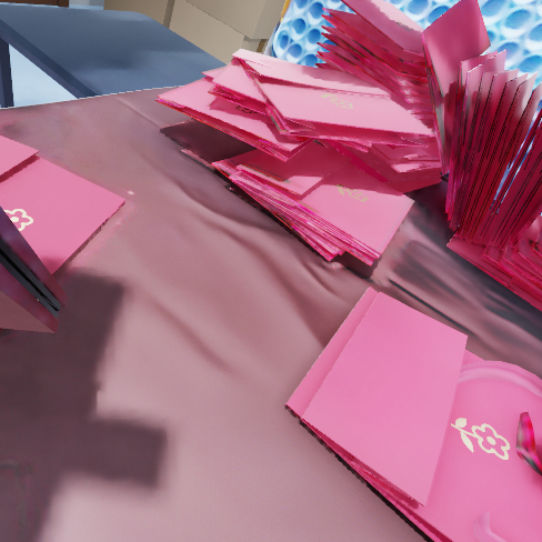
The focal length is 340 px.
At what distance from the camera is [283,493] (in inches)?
6.22

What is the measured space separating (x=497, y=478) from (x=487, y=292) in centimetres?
20.8

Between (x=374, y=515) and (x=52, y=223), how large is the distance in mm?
236

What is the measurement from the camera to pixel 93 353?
0.498ft

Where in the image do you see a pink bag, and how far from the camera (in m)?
[421, 439], 0.198 m

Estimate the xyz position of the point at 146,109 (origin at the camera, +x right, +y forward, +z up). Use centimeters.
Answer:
(-13.9, 35.1, 17.0)

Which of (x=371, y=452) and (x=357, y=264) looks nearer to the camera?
(x=371, y=452)

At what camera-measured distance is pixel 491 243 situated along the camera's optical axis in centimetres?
44.4

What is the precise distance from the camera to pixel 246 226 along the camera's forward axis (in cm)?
28.9

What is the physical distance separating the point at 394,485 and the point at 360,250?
0.173 metres

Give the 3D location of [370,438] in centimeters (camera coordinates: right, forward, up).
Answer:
(4.3, 18.8, -8.5)

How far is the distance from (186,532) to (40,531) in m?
0.056

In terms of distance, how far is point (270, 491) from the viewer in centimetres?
15.5

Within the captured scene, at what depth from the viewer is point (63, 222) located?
0.194 meters

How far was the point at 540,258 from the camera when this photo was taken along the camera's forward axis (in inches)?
16.48

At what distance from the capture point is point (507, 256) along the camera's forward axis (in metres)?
0.416
